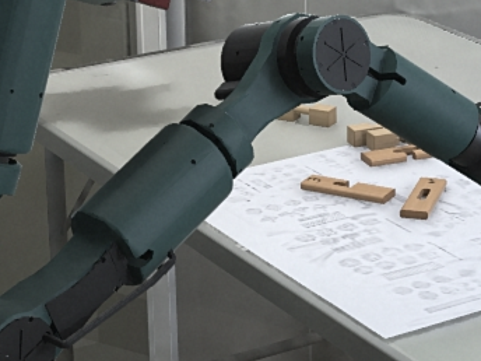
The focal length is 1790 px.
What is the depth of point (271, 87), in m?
1.157
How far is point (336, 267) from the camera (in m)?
1.618
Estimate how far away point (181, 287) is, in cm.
278.6
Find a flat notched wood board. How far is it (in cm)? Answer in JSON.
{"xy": [386, 193], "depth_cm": 176.6}
